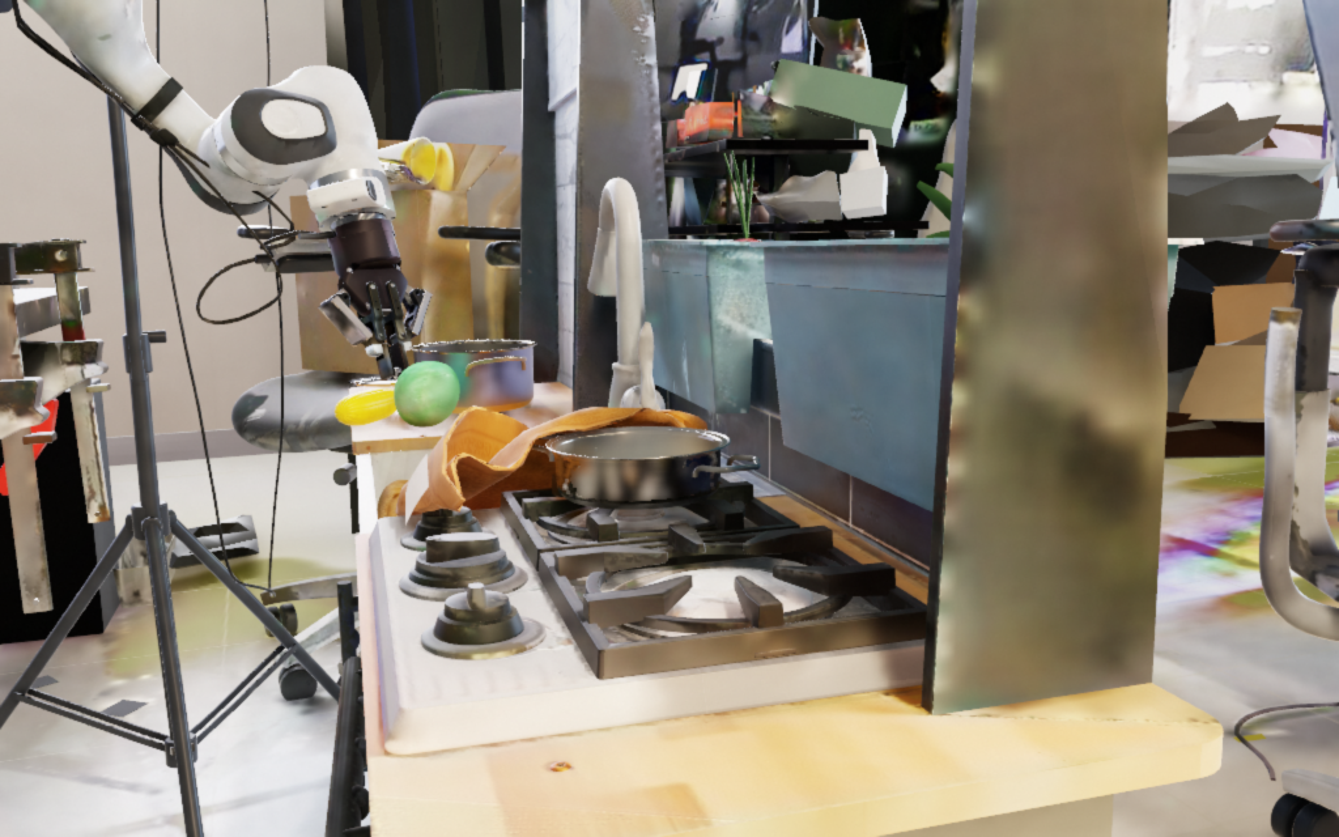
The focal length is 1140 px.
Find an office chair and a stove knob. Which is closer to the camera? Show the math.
Office chair: pixel (1288, 498), depth ≈ 105.1 cm
Stove knob: pixel (500, 623), depth ≈ 45.1 cm
Depths: 45.1 < 105.1
Closer: stove knob
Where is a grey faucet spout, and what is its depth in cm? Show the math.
Pixel: (611, 272)
Edges: (610, 180), (619, 364)
Size in pixels = sqrt((619 - 610)^2 + (364 - 180)^2) = 184 px
True size ≈ 14.5 cm
Distance = focal length * true size / size in pixels = 1140 * 14.5 / 184 = 89.8 cm
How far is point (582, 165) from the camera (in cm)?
102.2
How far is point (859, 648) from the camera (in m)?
0.445
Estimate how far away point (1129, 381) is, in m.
0.419
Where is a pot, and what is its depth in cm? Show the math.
Pixel: (679, 475)
Edges: (556, 468), (758, 468)
Size in pixels = 758 - 556 = 202 px
True size ≈ 10.7 cm
Distance = focal length * true size / size in pixels = 1140 * 10.7 / 202 = 60.4 cm
